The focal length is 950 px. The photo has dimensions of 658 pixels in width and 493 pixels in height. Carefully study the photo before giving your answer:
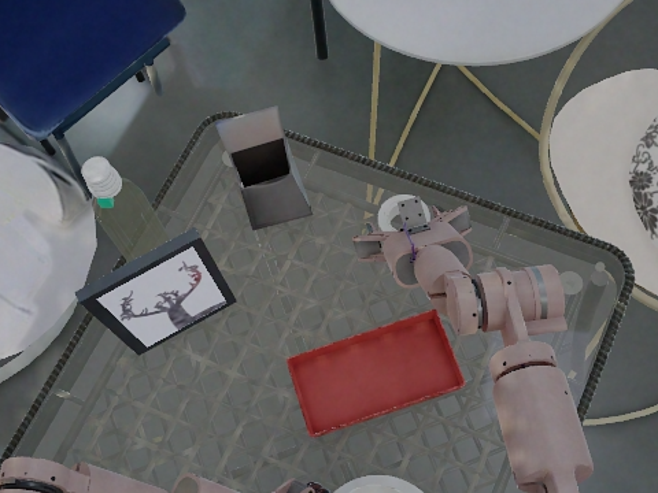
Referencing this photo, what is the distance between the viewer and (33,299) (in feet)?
5.503

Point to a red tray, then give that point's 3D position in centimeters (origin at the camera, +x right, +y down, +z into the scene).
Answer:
(343, 371), at (1.8, 15.6, 117.5)

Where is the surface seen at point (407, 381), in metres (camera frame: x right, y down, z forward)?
(0.097, 0.166, 1.162)

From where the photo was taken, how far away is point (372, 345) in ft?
3.888

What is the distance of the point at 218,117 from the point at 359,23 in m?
0.250

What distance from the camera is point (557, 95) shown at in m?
1.493

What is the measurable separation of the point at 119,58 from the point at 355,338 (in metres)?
0.766

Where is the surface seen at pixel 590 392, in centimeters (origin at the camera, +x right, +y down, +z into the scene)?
(31.2, 17.5, 113.5)

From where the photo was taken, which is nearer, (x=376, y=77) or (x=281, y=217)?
(x=281, y=217)

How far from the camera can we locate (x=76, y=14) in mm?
1708

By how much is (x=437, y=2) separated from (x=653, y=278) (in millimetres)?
524

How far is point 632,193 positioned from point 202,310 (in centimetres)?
70.3

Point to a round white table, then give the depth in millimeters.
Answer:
[474,36], 1358 millimeters

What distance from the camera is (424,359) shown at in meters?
1.171

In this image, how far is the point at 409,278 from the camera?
40.92 inches

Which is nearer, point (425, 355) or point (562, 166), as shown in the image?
point (425, 355)

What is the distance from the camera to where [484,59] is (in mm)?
1338

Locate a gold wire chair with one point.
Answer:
[546,162]

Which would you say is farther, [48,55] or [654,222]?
[48,55]

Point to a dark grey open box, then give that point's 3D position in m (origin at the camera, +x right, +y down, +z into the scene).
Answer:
(258, 154), at (-0.092, -0.121, 1.231)

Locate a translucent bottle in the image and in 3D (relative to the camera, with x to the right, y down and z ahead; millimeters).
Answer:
(117, 204), at (-246, -48, 1093)

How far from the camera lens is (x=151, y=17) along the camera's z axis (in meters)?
1.693
